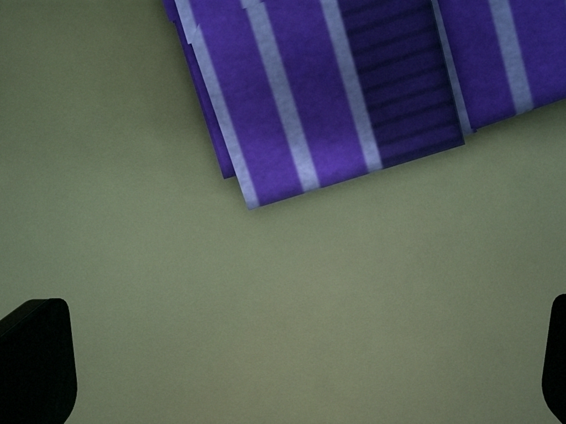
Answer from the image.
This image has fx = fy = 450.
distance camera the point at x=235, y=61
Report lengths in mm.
169
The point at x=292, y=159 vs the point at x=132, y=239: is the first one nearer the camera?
Yes
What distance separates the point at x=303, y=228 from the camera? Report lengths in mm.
201
